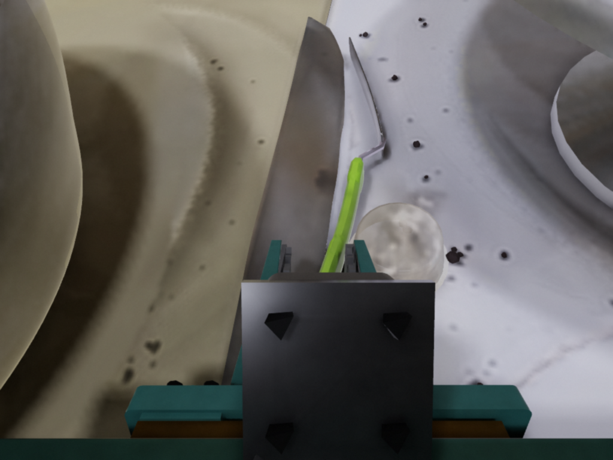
| depth to the surface at (x=26, y=226) (metres) | 0.115 |
| camera-to-green handled offset spatula at (x=348, y=219) distance (metres) | 0.176 |
| the surface at (x=194, y=113) camera depth (metres) | 0.253 |
| the surface at (x=230, y=188) depth value (metres) | 0.214 |
| d_depth(the surface at (x=506, y=41), the surface at (x=208, y=374)) (metres) | 0.092 |
| real distance the surface at (x=506, y=41) to the green handled offset spatula at (x=348, y=219) (metres) | 0.178 |
| the surface at (x=595, y=132) range from camera (metres) | 0.186 |
| the surface at (x=208, y=374) distance from the surface at (x=230, y=188) (metres) | 0.098 |
